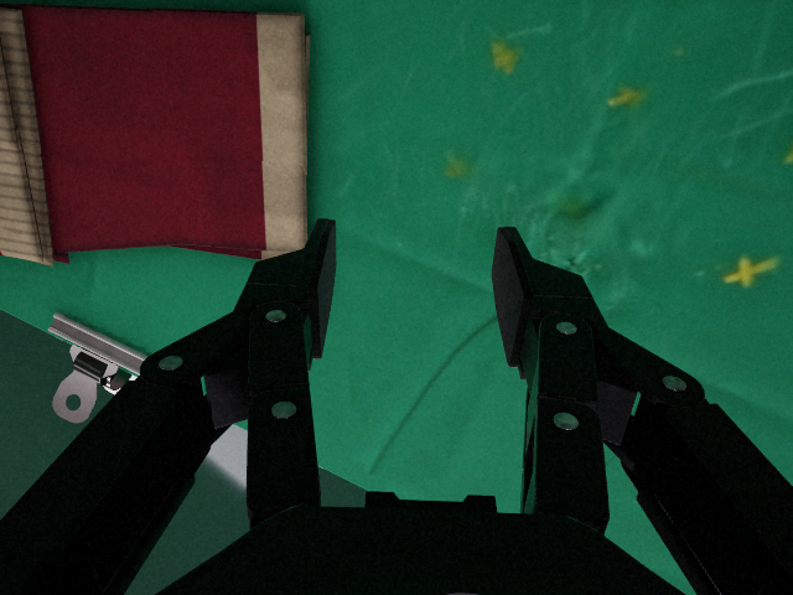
Query: Is the surface at (43, 99) on the gripper's right or left side?
Result: left
Query: The surface at (444, 357), relative to the gripper: left side or right side?
Result: right
Query: Along the approach vector, what's the offset from the TCP to the surface at (444, 357) in millimetres?
Result: 121
Query: Question for the scene: gripper goes 110 mm ahead in its facing direction — is the surface at (43, 99) still beyond it?
Result: yes
Query: How far do the fingertips need to slide left or right to match up with the surface at (20, 79) in millimetres? Count right as positive.
Result: -215
